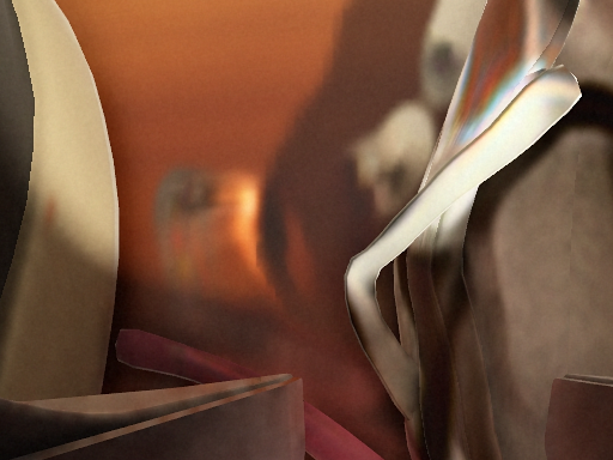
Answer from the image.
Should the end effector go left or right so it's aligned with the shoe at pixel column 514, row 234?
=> It's right for the shoe at pixel column 514, row 234.
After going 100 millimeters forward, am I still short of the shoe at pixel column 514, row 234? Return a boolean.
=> False
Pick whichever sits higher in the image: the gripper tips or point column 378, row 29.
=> Point column 378, row 29 is higher in the image.
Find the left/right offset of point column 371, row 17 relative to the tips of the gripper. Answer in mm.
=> 6 millimeters left.
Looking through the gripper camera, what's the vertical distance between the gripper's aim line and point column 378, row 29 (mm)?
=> 14 millimeters up relative to the gripper axis.
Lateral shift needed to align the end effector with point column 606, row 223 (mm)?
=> Looks like 36 millimeters right.
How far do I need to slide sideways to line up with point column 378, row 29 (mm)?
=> Just about 4 millimeters left.
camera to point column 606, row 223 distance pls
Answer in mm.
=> It's 135 millimeters away.
